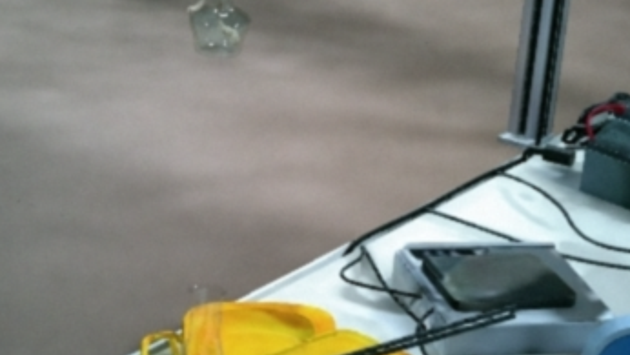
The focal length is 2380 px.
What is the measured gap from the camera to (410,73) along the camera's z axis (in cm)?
302.8

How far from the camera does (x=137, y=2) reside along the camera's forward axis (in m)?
3.208

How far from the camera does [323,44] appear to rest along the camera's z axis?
3108mm

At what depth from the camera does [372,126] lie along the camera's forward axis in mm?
2830

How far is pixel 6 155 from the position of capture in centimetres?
263.5

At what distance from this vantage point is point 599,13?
3351 millimetres

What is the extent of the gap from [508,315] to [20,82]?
2.857ft

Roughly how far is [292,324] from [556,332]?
25.3 centimetres

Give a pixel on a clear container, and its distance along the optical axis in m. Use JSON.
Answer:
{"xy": [210, 35], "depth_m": 2.993}

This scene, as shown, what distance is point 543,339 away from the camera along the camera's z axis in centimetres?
227.4

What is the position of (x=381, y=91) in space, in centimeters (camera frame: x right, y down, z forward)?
(8.2, -10.6, 295.1)

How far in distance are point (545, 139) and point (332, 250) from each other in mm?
454

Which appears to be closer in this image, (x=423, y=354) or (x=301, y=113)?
(x=423, y=354)

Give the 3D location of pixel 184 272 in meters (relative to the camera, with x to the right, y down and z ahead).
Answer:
(-0.130, 0.095, 2.379)

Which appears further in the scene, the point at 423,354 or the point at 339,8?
the point at 339,8

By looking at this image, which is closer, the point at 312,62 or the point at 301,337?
the point at 301,337

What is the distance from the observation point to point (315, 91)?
292.9 cm

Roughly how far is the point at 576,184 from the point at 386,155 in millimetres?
218
